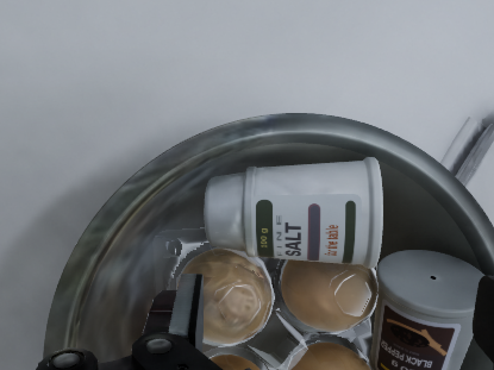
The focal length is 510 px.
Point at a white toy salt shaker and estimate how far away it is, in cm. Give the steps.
Location: (345, 208)
Opposite edges: (203, 212), (383, 212)
Size in pixels = 383 - 203 = 180 px
Real size ≈ 6.8 cm
Distance from the camera = focal length · real size / size in pixels = 510 · 6.8 / 180 = 19.3 cm
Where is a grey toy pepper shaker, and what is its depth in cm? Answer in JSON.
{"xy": [442, 320], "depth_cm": 19.5}
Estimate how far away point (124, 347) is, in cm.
24.2
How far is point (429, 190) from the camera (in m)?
0.21
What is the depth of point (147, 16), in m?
0.26
